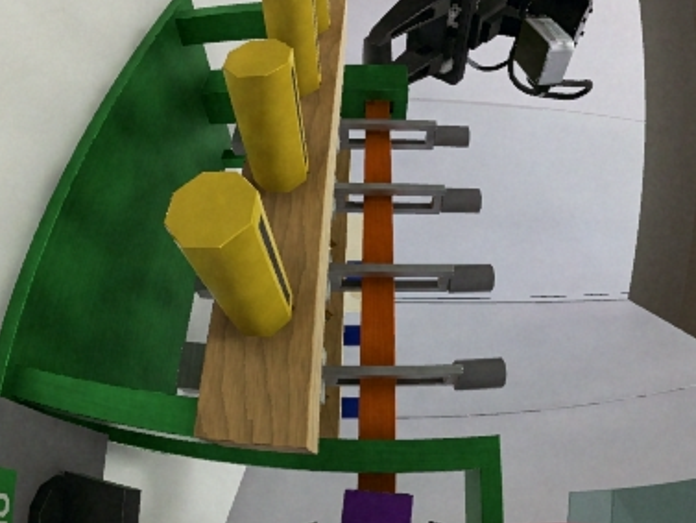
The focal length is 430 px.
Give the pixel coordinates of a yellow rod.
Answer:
(252, 274)

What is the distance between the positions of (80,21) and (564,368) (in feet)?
2.136

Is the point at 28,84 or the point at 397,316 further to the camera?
the point at 397,316

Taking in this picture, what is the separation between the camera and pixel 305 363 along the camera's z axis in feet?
0.323

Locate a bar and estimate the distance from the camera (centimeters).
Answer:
[381,339], 17.0 centimeters

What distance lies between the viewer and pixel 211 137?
0.263 meters

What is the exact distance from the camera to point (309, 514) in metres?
0.323

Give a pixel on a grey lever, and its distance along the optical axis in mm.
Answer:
(440, 193), 199 mm

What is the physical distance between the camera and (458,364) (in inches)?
6.15

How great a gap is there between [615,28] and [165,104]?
3.077 feet

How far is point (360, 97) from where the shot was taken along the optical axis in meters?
0.237

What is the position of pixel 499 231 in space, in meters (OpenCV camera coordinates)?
(0.303, -0.057, 0.820)

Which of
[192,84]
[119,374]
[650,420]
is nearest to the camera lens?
[119,374]

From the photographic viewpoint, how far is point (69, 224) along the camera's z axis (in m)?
0.128

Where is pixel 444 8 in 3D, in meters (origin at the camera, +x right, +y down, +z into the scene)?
(0.066, -0.176, 0.256)

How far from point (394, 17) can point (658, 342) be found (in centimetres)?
69.5

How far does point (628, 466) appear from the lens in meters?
0.335

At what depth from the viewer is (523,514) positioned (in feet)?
1.000

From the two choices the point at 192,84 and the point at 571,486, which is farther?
the point at 571,486

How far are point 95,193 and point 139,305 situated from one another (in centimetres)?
6.0
